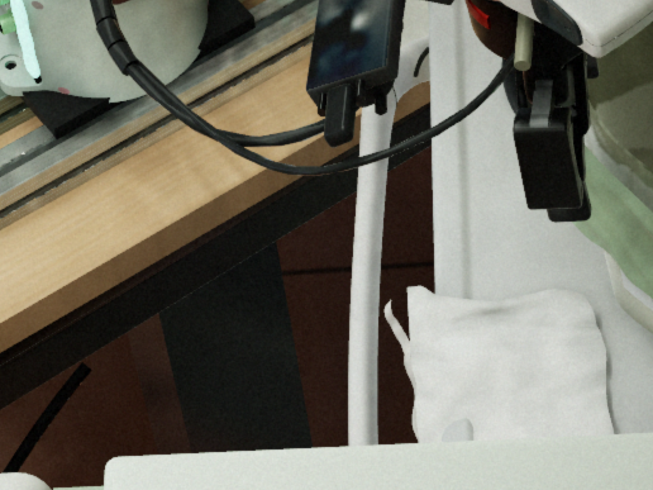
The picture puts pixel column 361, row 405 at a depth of 1.84 m.
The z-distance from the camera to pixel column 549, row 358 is 1.77 m.
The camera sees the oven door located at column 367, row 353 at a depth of 1.87 m.
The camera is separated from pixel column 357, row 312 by 1.89 m.
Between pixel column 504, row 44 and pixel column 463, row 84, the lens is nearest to pixel column 504, row 44.
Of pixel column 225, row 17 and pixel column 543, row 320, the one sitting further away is pixel column 225, row 17.
